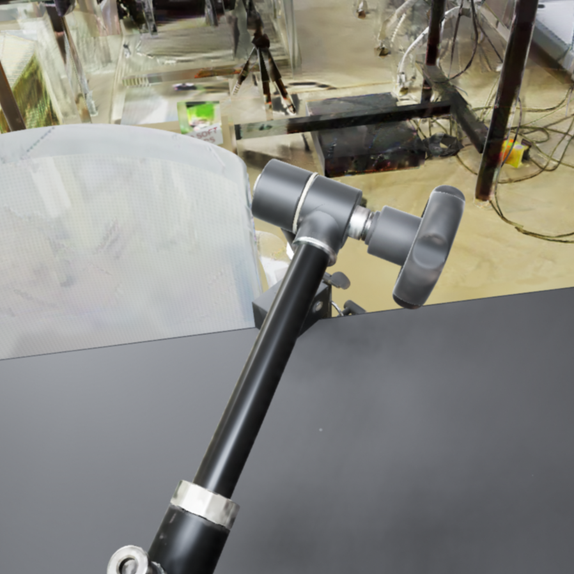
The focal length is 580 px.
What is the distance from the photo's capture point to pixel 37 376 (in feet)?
1.786

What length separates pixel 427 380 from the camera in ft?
1.701

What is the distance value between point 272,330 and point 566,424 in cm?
31.2

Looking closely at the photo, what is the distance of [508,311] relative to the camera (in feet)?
1.884

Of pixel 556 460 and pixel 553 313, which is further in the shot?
pixel 553 313

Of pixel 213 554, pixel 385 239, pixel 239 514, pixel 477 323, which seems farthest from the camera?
pixel 477 323

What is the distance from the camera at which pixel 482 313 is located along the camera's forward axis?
574 millimetres

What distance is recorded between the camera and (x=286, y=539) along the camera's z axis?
0.421 meters

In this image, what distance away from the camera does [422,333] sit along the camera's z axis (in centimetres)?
55.9

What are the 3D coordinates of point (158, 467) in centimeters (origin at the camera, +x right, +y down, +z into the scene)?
(-10.5, 14.8, 46.9)

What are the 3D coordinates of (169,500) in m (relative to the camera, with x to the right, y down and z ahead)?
(-0.092, 0.167, 0.448)

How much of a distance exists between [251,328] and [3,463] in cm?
24.8

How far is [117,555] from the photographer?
0.709 feet

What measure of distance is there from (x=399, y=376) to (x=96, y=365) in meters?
0.285

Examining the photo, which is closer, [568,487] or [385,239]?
[385,239]

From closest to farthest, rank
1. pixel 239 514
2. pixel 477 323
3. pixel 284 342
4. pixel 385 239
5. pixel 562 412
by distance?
pixel 284 342 → pixel 385 239 → pixel 239 514 → pixel 562 412 → pixel 477 323

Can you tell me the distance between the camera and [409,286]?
1.006 ft

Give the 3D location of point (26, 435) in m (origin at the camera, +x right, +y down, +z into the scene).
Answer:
(-0.226, 0.129, 0.497)

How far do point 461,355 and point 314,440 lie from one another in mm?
165

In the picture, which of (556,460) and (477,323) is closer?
(556,460)

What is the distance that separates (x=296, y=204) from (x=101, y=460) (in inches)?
11.44

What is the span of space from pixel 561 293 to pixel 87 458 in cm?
47.8

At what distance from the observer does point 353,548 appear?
0.414 metres
